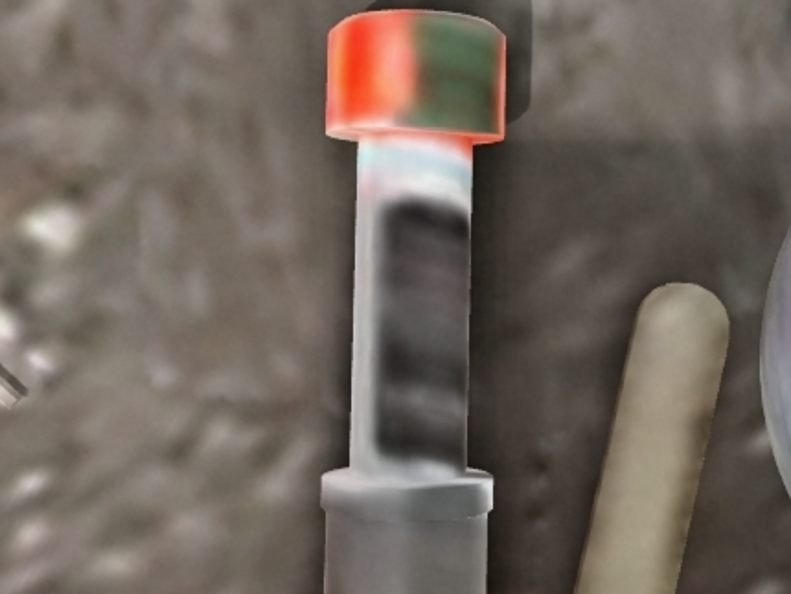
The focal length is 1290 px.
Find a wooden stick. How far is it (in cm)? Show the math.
Position in the image: (666, 451)
Opposite edges: (598, 482), (693, 503)
Size in pixels = sqrt((693 - 598)**2 + (503 - 482)**2) = 97 px
Actual size ~ 1.2 cm
Depth = focal length * actual size / size in pixels = 1290 * 1.2 / 97 = 16.0 cm
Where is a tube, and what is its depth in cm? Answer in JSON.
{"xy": [424, 118], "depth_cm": 13.5}
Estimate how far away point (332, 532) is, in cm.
13.7
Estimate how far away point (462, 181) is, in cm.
14.1
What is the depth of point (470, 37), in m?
0.138
